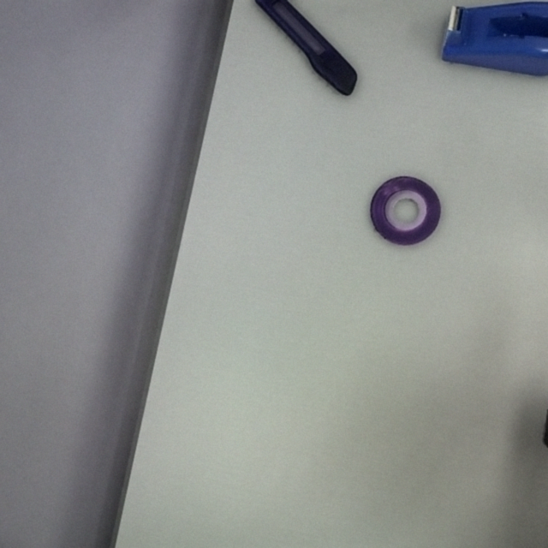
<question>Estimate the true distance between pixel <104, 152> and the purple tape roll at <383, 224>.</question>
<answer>0.286m</answer>
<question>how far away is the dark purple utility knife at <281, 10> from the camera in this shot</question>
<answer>0.972m</answer>
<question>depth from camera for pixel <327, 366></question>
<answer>0.903m</answer>
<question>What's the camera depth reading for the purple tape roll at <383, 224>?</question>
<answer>0.913m</answer>
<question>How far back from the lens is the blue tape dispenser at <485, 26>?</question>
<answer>0.902m</answer>
